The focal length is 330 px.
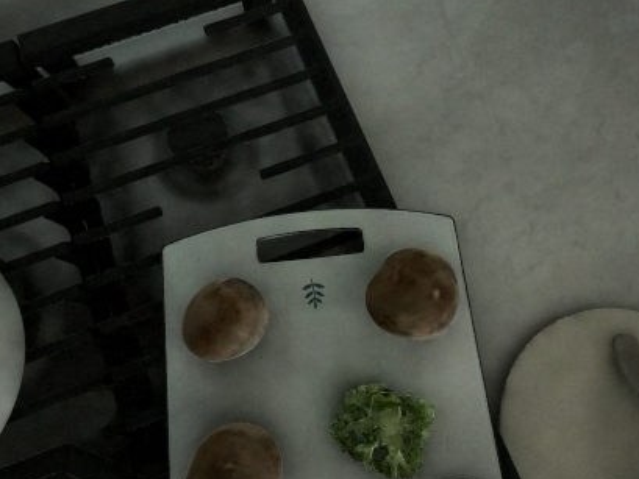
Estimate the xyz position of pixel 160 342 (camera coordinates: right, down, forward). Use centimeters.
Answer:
(-14.5, 9.4, 28.1)

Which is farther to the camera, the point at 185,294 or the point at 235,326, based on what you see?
the point at 185,294

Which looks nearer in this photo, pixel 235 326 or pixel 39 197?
pixel 235 326

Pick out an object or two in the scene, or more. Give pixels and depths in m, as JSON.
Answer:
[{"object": "broccoli floret", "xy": [381, 425], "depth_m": 0.186}, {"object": "hob grate", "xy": [39, 49], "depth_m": 0.267}, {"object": "brown mushroom", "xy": [422, 283], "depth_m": 0.192}]

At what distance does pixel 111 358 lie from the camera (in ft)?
0.798

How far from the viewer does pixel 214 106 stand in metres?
0.269

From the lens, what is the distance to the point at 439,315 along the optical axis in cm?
19.2

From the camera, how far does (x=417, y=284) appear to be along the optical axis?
0.190 metres

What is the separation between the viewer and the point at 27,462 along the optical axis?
0.196m

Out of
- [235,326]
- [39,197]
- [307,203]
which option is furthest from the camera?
[39,197]

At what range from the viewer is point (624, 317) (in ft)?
0.967

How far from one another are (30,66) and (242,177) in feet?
0.652

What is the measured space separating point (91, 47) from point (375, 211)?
28.0 centimetres

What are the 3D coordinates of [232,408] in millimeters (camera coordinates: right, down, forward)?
(-59, 113, 209)

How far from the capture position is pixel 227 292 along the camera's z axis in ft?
0.603

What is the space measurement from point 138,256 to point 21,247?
0.108m

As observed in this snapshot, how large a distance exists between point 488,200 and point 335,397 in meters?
0.226

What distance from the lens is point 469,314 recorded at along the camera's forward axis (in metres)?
0.239
